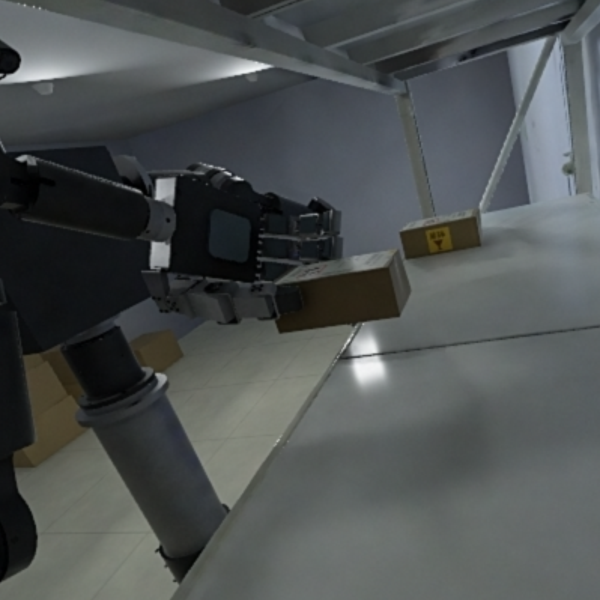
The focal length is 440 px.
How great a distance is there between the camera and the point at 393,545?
236 millimetres

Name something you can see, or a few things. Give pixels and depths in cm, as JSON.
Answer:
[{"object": "brown parcel", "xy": [334, 290], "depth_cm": 47.4}]

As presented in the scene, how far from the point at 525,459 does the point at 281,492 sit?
0.560 feet

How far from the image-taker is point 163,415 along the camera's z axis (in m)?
0.939

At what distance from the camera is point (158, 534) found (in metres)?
0.980

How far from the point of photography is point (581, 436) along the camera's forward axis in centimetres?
25.1

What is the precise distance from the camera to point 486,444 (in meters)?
0.280

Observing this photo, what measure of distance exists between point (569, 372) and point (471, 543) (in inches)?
7.14

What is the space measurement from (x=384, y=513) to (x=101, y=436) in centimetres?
77.9

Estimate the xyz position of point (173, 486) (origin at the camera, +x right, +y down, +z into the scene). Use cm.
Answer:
(-22.6, 38.2, 94.4)

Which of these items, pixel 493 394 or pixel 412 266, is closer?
pixel 493 394

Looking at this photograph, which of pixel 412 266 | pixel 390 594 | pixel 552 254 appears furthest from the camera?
pixel 412 266

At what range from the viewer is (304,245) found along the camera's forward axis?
0.587m

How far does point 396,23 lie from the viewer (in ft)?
1.685

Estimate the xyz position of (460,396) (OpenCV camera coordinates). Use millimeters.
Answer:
(140, 83, 345)

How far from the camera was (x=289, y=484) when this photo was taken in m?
0.322

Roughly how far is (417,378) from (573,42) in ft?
2.813

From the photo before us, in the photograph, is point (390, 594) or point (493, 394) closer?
point (390, 594)
